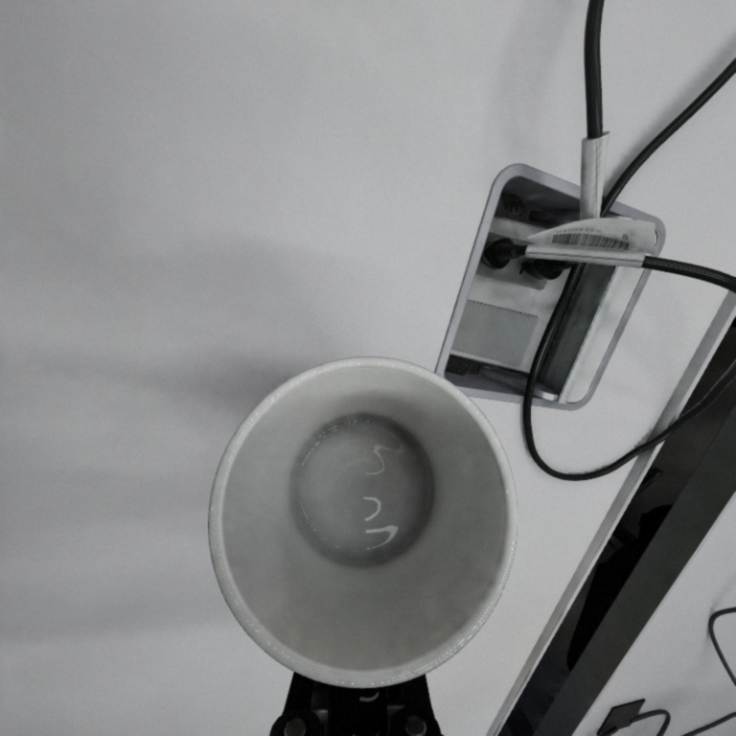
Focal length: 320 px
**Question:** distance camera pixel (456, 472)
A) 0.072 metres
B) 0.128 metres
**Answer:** B

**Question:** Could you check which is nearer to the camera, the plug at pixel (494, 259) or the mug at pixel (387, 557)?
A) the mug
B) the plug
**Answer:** A

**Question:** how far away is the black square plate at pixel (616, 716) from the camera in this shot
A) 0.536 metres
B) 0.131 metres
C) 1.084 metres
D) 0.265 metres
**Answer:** A

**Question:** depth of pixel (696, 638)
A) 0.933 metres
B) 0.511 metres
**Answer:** B

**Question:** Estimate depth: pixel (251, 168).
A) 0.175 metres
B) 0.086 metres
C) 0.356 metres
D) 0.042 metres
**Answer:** A

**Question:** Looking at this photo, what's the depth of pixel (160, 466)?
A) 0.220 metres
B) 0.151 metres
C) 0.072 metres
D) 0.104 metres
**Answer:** A

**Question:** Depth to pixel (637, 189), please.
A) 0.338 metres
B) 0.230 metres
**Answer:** B

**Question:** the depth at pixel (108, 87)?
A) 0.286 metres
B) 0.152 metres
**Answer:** B

